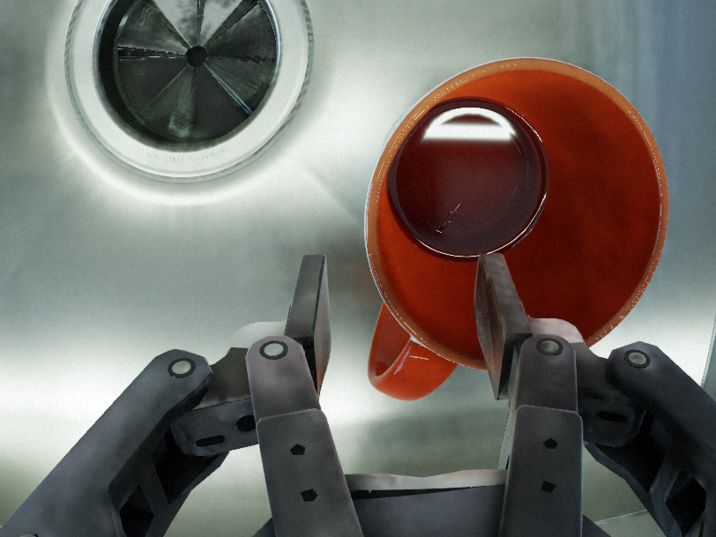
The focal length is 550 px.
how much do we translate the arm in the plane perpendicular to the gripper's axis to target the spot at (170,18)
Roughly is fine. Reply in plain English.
11 centimeters to the left and 6 centimeters up to line up with the spot at (170,18).
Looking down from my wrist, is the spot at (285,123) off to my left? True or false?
true
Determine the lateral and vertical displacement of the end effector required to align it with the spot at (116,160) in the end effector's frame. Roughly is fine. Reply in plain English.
13 centimeters to the left and 0 centimeters up, roughly.
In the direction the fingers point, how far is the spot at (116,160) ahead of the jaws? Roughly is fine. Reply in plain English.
Looks like 10 centimeters.
